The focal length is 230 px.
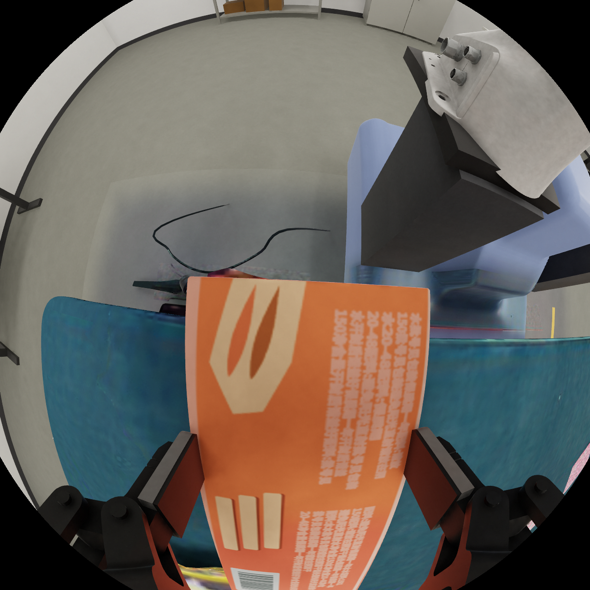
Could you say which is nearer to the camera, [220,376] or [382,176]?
[220,376]

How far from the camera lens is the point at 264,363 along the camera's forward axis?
0.071 metres

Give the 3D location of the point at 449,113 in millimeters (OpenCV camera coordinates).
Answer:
(131, -154, 122)

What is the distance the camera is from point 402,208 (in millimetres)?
267

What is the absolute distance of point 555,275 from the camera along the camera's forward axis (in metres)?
0.303

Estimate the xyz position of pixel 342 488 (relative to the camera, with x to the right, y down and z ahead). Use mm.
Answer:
(18, 75, 66)

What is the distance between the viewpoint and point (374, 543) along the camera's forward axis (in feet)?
0.203

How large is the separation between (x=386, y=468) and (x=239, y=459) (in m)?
0.056

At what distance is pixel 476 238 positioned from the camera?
242 millimetres

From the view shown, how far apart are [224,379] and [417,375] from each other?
6.7 cm

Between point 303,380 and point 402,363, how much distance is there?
0.034 m

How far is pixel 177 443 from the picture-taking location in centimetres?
6.1

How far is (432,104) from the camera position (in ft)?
0.421

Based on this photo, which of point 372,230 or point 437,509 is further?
point 372,230

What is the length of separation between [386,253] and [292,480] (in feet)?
1.218

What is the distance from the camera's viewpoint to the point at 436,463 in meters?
0.049

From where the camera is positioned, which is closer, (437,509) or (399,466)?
(437,509)

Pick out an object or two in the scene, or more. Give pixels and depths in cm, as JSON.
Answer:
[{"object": "orange box", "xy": [294, 515], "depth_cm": 6.5}]
